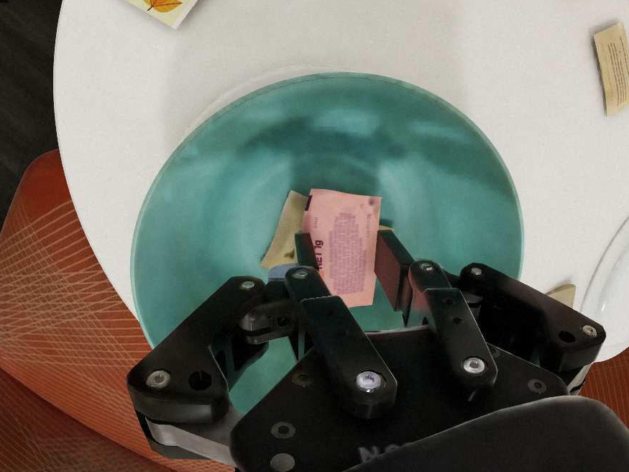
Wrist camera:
Gripper needs to go left or right to reach the brown sugar packet located at [614, 59]?
Right for the brown sugar packet located at [614, 59].
Quick one: in the hand's frame, is the brown sugar packet located at [614, 59] up or down from the tool line, and how far in inches?
Shift 4.7 inches up to line up.
